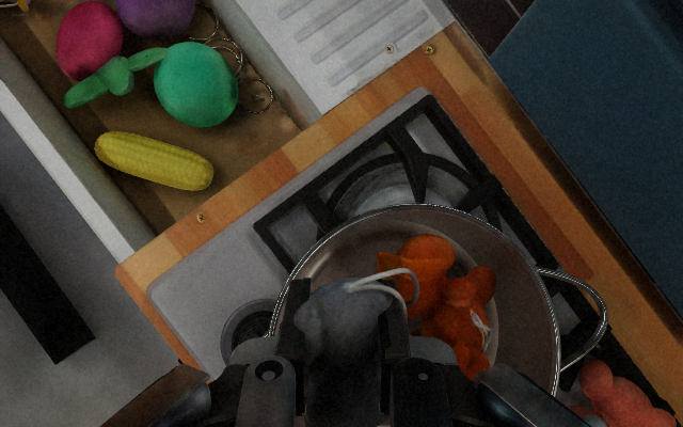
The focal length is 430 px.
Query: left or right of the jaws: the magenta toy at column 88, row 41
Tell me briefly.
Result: Left, that's it.
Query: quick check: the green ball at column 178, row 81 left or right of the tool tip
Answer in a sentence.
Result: That's left.
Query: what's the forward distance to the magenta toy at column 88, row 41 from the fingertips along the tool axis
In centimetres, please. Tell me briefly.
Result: 22.2 cm in the pointing direction.
